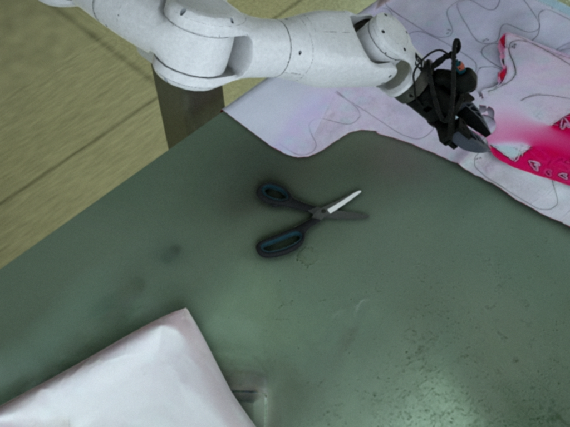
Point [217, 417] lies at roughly 128 centimeters from the camera.
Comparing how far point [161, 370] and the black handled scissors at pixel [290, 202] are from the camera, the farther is the black handled scissors at pixel [290, 202].
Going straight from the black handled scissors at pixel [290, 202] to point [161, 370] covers 38 centimeters.
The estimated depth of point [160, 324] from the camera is 138 centimeters.
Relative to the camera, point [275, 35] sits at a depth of 126 centimeters.
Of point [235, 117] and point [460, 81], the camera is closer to point [460, 81].
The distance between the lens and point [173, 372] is 132 centimeters.
